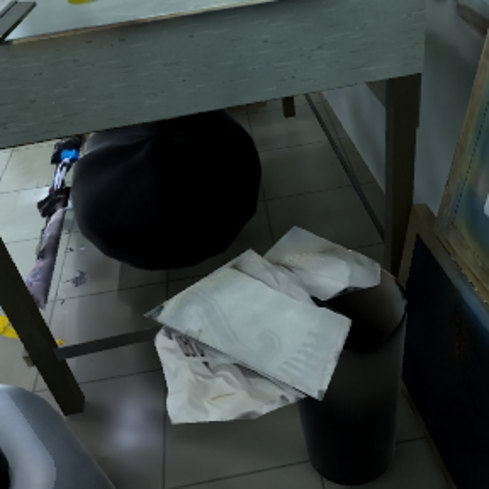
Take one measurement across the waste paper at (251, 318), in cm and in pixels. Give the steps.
Physical size ≈ 14.8 cm
Endpoints: (234, 356), (276, 268)
Apparent size = √((276 − 234)² + (356 − 268)²) = 98 px
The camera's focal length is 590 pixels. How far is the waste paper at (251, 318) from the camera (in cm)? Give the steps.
Depth = focal length × physical size ÷ apparent size = 590 × 14.8 ÷ 98 = 89.1 cm
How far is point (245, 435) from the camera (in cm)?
121.2
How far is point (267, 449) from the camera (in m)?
1.183
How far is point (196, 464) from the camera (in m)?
1.171
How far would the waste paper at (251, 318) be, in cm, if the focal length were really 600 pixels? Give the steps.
Depth = focal length × physical size ÷ apparent size = 600 × 14.8 ÷ 98 = 90.6 cm
